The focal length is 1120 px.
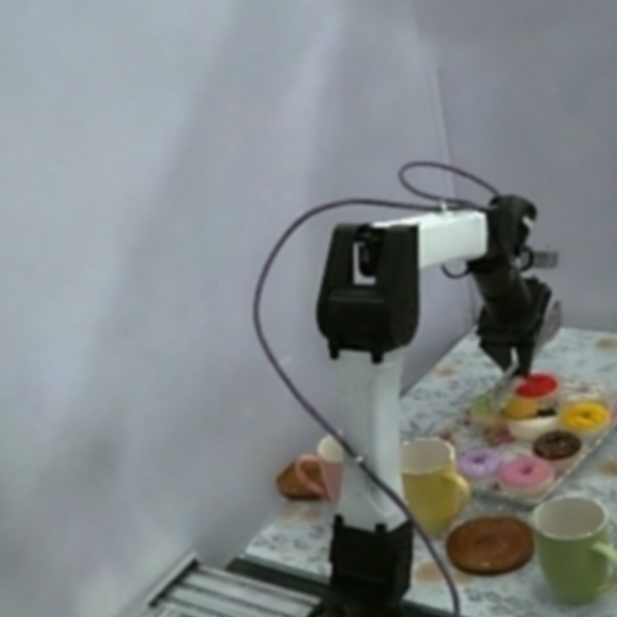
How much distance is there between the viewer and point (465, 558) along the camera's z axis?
53.14 inches

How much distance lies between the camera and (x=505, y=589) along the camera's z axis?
4.263 feet

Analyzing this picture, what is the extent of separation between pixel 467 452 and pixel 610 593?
313 millimetres

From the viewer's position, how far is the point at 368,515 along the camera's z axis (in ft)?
3.886

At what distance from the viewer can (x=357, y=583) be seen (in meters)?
1.226

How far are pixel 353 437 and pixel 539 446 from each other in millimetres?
419

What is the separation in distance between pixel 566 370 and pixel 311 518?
0.495 metres

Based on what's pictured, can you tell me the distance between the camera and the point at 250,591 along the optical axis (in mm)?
1394

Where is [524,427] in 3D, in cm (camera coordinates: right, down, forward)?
(29.9, 16.5, 155.8)

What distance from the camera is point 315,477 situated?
158.9cm

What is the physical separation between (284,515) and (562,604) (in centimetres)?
42.2

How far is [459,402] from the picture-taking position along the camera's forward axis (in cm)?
171.5

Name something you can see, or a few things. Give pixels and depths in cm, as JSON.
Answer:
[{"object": "green cup", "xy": [566, 555], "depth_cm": 120.9}, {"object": "pink donut", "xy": [532, 478], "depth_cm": 143.5}, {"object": "brown saucer", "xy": [477, 537], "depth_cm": 138.5}]

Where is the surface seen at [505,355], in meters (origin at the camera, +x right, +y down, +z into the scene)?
(0.263, 0.063, 1.509)

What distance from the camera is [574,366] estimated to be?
5.736ft

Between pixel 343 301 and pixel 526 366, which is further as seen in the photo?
pixel 526 366
